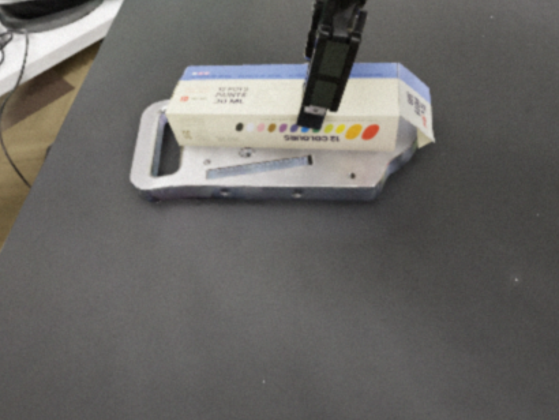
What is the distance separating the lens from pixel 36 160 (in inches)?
61.77

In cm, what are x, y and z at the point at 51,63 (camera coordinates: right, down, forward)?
(-37.0, -23.9, 63.6)

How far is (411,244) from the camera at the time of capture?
33.9 centimetres

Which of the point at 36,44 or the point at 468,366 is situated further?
the point at 36,44

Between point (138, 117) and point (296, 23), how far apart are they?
25.0cm

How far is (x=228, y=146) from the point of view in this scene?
0.394 metres

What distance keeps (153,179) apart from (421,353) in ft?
0.855

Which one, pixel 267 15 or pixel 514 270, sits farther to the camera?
pixel 267 15

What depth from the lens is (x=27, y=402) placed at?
11.84 inches

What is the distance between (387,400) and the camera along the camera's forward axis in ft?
0.916

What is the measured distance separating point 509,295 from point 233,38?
1.428 ft

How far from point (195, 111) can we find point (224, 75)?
0.053 m

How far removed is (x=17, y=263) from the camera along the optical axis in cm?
36.9

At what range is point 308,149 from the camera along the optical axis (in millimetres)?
381

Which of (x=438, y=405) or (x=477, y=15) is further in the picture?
(x=477, y=15)

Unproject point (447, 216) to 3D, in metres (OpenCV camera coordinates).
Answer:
(0.137, 0.002, 0.350)

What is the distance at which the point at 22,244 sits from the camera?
38.1 cm

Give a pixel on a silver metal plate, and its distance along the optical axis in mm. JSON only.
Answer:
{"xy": [231, 179], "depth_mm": 370}
